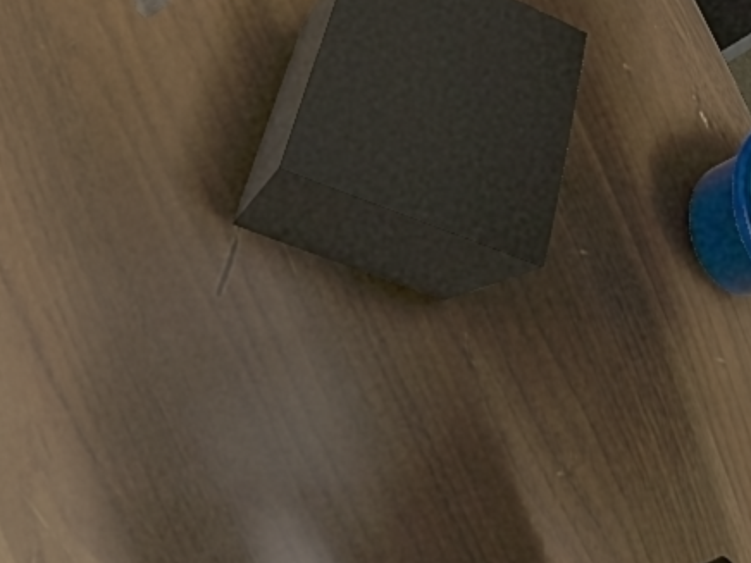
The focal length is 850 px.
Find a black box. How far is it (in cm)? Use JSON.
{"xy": [400, 71], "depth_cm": 25.8}
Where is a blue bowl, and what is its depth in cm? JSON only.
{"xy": [738, 235], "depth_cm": 33.3}
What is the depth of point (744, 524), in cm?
33.6
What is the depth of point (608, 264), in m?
0.351
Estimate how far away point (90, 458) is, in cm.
27.0
